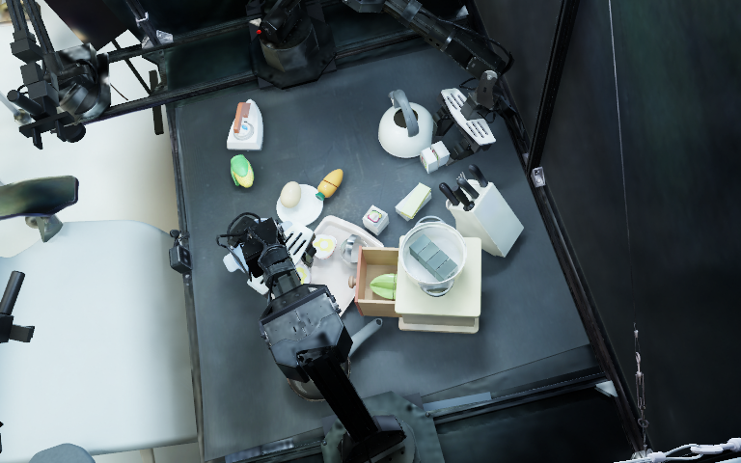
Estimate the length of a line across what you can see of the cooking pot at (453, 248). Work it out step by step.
Real size ≈ 11.9 cm
Edges: (412, 281), (456, 229)
Size in pixels = sqrt((456 - 412)^2 + (281 - 229)^2) = 68 px
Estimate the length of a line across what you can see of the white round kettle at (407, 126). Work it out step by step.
Real size ≈ 12.1 cm
Edges: (398, 158), (415, 103)
Size in pixels = sqrt((415 - 398)^2 + (158 - 103)^2) = 58 px
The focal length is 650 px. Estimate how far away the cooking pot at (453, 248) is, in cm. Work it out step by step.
Depth = focal length * real size / size in pixels = 650 * 11.9 / 68 = 113.8 cm
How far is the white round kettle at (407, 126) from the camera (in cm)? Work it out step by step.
Depth = focal length * real size / size in pixels = 650 * 12.1 / 58 = 135.6 cm
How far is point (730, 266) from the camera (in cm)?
68.7
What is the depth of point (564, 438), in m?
1.134
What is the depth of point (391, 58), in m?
1.513
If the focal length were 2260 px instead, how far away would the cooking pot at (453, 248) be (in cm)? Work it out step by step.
Depth = focal length * real size / size in pixels = 2260 * 11.9 / 68 = 395.5 cm
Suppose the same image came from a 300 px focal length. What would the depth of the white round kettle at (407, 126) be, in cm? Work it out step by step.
Depth = focal length * real size / size in pixels = 300 * 12.1 / 58 = 62.6 cm
